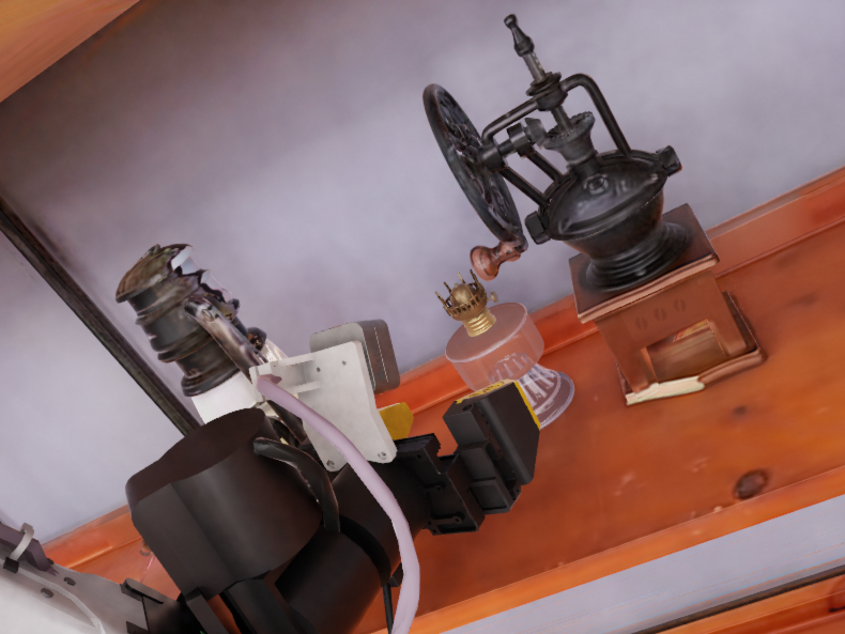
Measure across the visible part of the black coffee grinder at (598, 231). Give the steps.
True size ≈ 26.8 cm
Endpoints: (428, 84), (752, 364)
Size in the image = √((752 - 428)² + (364 - 84)²) = 428 px
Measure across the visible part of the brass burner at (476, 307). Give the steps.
True size ≈ 4.0 cm
Endpoints: (453, 285), (493, 324)
Size in the image = √((493 - 453)² + (324 - 285)²) = 56 px
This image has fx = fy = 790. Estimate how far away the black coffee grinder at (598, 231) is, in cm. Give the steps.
Distance from the camera = focal length × true size / size in the image = 790 × 26.8 / 428 = 49.5 cm
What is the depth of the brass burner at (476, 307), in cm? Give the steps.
Distance from the camera = focal length × true size / size in the image = 790 × 4.0 / 56 = 56.4 cm
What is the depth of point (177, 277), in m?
0.516
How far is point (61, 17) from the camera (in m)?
0.460
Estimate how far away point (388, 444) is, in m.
0.430
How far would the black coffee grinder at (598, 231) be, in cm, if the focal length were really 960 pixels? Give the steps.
Distance from the camera = focal length × true size / size in the image = 960 × 26.8 / 428 = 60.1 cm
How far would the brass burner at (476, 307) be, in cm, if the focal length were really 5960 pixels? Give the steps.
Distance from the camera = focal length × true size / size in the image = 5960 × 4.0 / 56 = 425.7 cm
